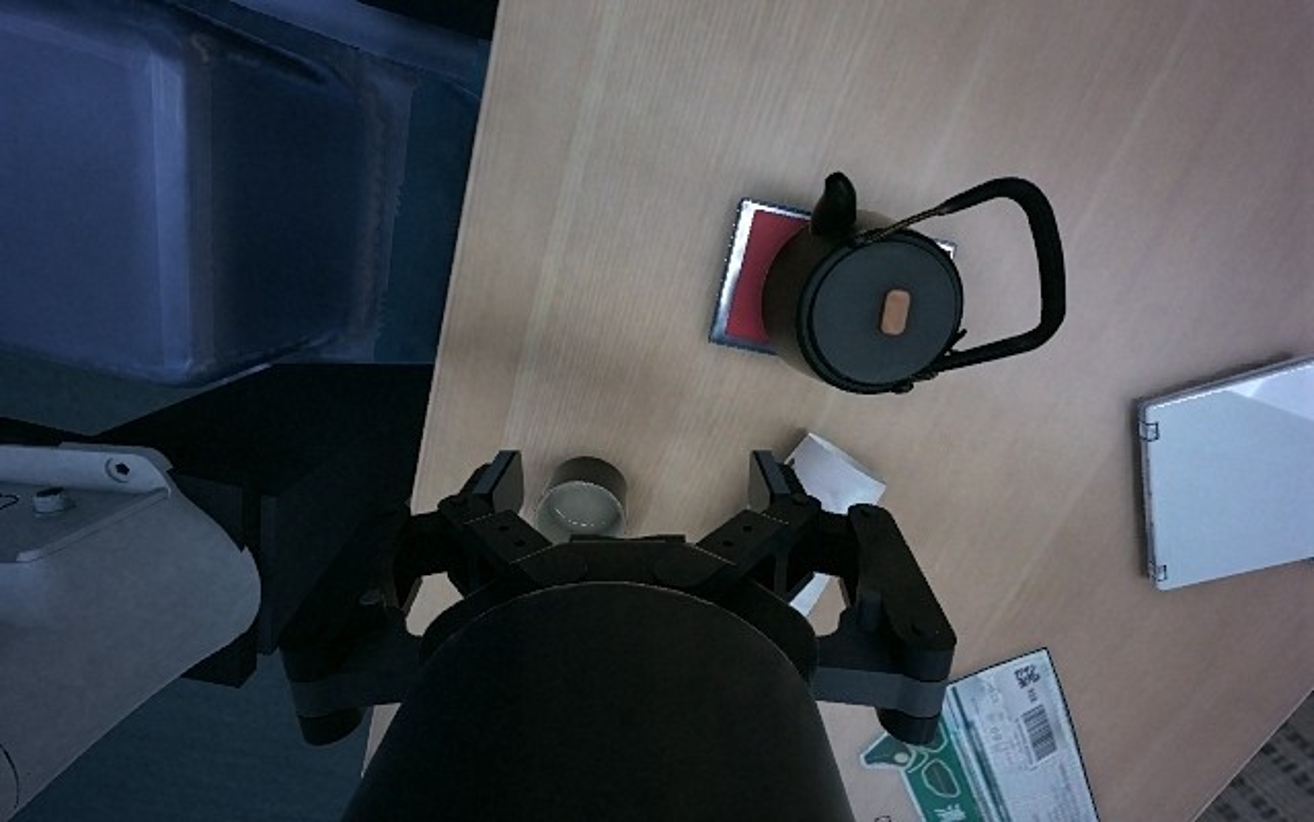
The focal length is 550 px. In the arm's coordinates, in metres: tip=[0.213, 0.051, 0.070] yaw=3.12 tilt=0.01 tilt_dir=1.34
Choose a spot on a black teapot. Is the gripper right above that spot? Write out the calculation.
Black teapot: at (787, 305)
Going straight down, the gripper lands at: (644, 371)
Offset right in the image ≈ 0.072 m
Offset up in the image ≈ 0.050 m
Image right, in the arm's axes = (cos(yaw), sin(yaw)) = (cos(3.12), sin(3.12)) = (-1.000, 0.022)
Image up, in the arm's axes = (-sin(yaw), cos(yaw)) = (-0.022, -1.000)
Move = offset right × image right + offset up × image up = 0.072 × (-1.000, 0.022) + 0.050 × (-0.022, -1.000) = (-0.073, -0.048) m
New position = tip + move = (0.213, 0.051) + (-0.073, -0.048) = (0.140, 0.003) m
Distance to move = √((-0.073)² + (-0.048)²) = 0.087 m
Lined up (within 0.02 m)? 0.087 ≥ 0.02, so no
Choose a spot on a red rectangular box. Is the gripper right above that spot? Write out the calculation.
Red rectangular box: at (766, 225)
Going straight down, the gripper lands at: (644, 371)
Offset right in the image ≈ 0.068 m
Offset up in the image ≈ 0.086 m
Image right, in the arm's axes = (cos(yaw), sin(yaw)) = (cos(3.12), sin(3.12)) = (-1.000, 0.022)
Image up, in the arm's axes = (-sin(yaw), cos(yaw)) = (-0.022, -1.000)
Move = offset right × image right + offset up × image up = 0.068 × (-1.000, 0.022) + 0.086 × (-0.022, -1.000) = (-0.070, -0.085) m
New position = tip + move = (0.213, 0.051) + (-0.070, -0.085) = (0.143, -0.034) m
Distance to move = √((-0.070)² + (-0.085)²) = 0.110 m
Lined up (within 0.02 m)? 0.110 ≥ 0.02, so no
